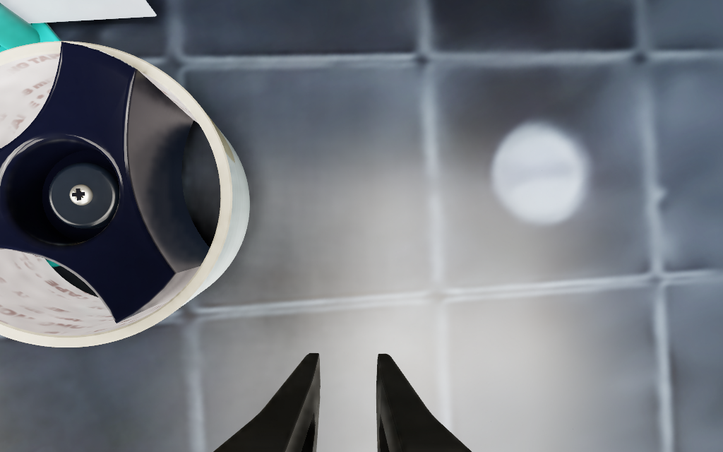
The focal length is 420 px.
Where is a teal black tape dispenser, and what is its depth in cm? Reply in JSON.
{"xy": [75, 156], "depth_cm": 13.0}
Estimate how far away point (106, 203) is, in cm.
12.6
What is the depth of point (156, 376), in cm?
16.8
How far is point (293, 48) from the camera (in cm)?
17.6
